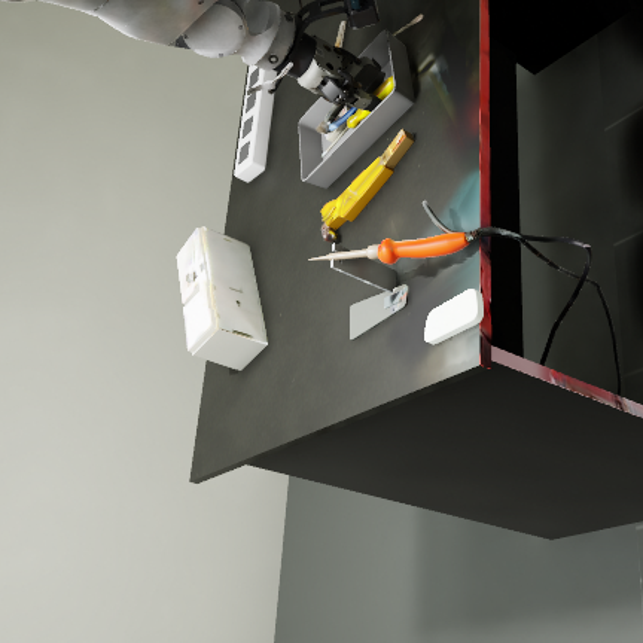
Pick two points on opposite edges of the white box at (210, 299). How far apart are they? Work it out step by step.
Real span ≈ 11.2 cm
Edges: (183, 303), (258, 294)
Apparent span = √((258 - 183)² + (303 - 294)²) = 76 px
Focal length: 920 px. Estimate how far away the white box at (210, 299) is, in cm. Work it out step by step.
Distance = focal length × real span / apparent span = 920 × 11.2 / 76 = 135.6 cm
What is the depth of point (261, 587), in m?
2.51
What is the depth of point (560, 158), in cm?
220.4
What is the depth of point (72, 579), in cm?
217.7
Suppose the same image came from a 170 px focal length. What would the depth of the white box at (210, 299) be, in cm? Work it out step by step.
Distance = focal length × real span / apparent span = 170 × 11.2 / 76 = 25.1 cm
